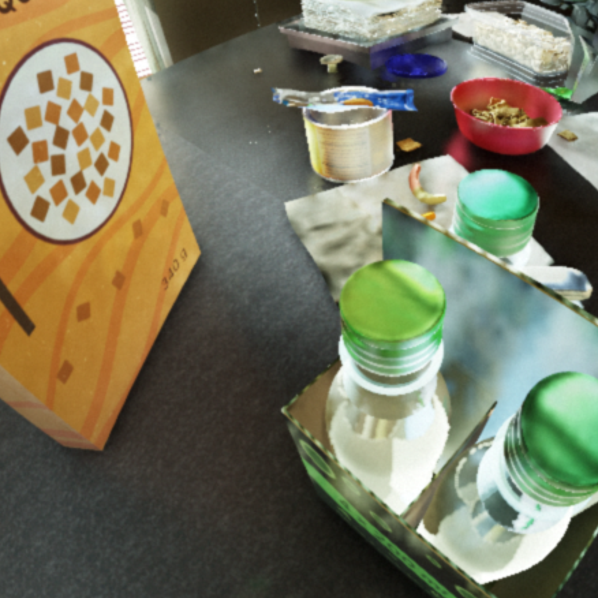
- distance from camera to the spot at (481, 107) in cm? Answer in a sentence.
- The depth at the spot at (481, 107) is 45.0 cm.
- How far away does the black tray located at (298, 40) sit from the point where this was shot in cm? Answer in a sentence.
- The black tray located at (298, 40) sits 66.0 cm from the camera.
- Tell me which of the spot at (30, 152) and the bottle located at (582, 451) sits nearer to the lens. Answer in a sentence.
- When the spot at (30, 152) and the bottle located at (582, 451) are compared by distance to the camera, the closer is the bottle located at (582, 451).
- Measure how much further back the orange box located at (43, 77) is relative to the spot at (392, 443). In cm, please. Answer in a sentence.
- How much farther the orange box located at (43, 77) is than the spot at (392, 443) from the camera: 4.5 cm.
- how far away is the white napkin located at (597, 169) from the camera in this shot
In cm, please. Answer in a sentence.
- The white napkin located at (597, 169) lies at roughly 36.9 cm from the camera.
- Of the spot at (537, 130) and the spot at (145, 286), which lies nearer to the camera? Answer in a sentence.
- Between the spot at (537, 130) and the spot at (145, 286), the one closer to the camera is the spot at (145, 286).
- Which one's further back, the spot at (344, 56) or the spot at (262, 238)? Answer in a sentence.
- Of the spot at (344, 56) and the spot at (262, 238), the camera is farther from the spot at (344, 56).
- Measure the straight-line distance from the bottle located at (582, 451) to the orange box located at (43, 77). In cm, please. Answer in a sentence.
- The distance separating the bottle located at (582, 451) and the orange box located at (43, 77) is roughly 25.2 cm.
